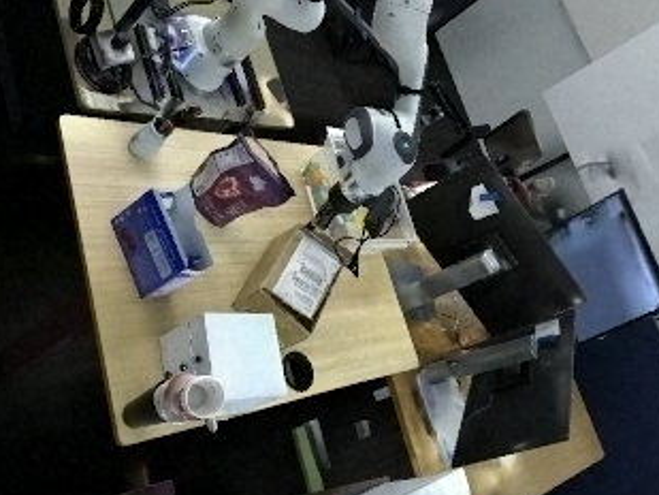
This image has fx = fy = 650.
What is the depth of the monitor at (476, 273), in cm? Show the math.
Actual size ~ 52.1 cm
Edges: (426, 189), (509, 330)
Size in the image = sqrt((509 - 426)**2 + (330 - 189)**2) = 164 px
Depth = focal length * actual size / size in the image = 650 * 52.1 / 164 = 206.5 cm
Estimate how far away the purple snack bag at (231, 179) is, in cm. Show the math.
Actual size ~ 15.8 cm
Edges: (213, 151), (253, 211)
Size in the image = sqrt((253 - 213)**2 + (211 - 151)**2) = 72 px
Depth = focal length * actual size / size in the image = 650 * 15.8 / 72 = 142.6 cm
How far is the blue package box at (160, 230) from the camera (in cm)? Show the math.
Actual size ~ 19.2 cm
Edges: (145, 192), (182, 285)
Size in the image = sqrt((182 - 145)**2 + (285 - 192)**2) = 100 px
Depth = focal length * actual size / size in the image = 650 * 19.2 / 100 = 124.8 cm
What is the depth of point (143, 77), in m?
1.630
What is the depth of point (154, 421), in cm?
111.3
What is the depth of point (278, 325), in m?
1.433
